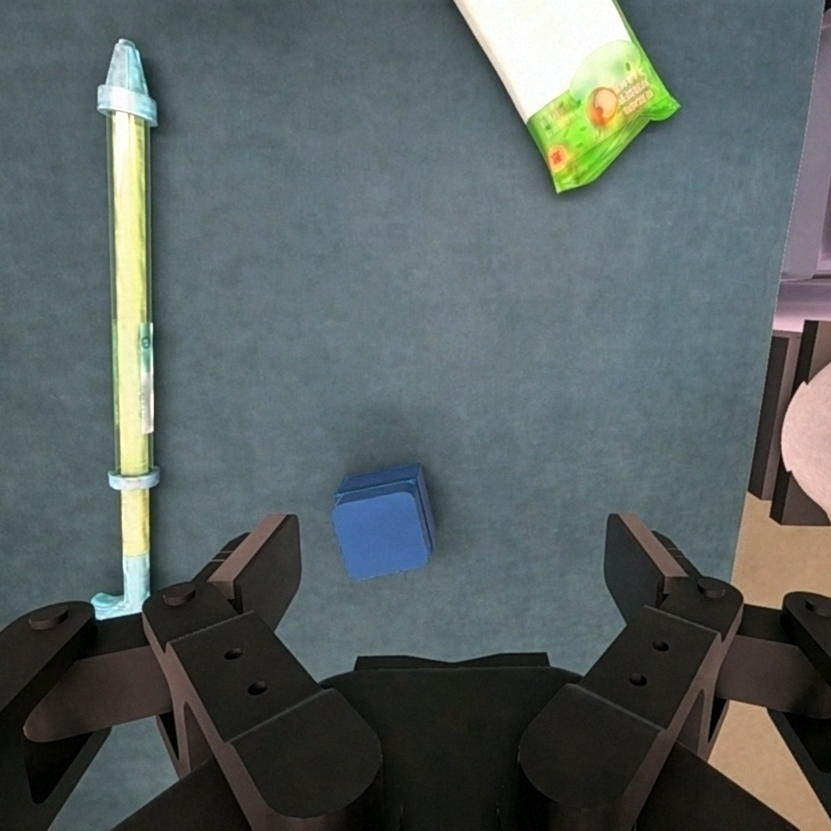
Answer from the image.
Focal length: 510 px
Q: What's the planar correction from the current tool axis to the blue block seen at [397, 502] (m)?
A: Left 0.043m; down 0.070m
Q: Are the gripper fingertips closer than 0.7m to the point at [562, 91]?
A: Yep
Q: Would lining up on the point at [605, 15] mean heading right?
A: Yep
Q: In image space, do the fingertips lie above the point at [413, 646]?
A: Yep
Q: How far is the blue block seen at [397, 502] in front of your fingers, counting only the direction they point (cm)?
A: 20.5cm
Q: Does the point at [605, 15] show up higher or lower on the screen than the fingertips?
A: Higher
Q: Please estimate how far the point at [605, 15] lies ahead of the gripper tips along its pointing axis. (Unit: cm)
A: 23.1cm
